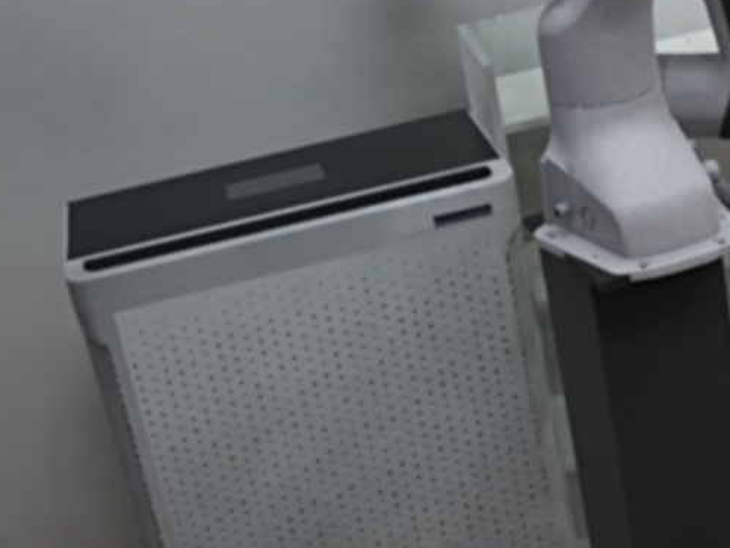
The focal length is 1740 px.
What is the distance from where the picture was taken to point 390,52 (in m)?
2.334

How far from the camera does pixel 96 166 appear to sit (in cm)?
234.4

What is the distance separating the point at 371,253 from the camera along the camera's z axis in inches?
79.01

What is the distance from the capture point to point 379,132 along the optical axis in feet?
7.319

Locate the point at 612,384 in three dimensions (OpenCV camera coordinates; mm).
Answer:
(248, 111, 1758)

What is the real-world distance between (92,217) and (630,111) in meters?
0.757

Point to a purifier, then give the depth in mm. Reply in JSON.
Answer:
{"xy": [309, 547], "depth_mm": 2140}

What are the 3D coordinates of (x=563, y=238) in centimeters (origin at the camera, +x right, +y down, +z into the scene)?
(19.6, -3.5, 173.6)

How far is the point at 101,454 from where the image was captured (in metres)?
2.506

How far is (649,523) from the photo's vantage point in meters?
1.827

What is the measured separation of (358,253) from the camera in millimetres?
2004

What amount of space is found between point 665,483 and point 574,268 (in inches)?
10.85

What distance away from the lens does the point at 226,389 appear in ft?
6.700

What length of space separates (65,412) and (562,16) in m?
1.116
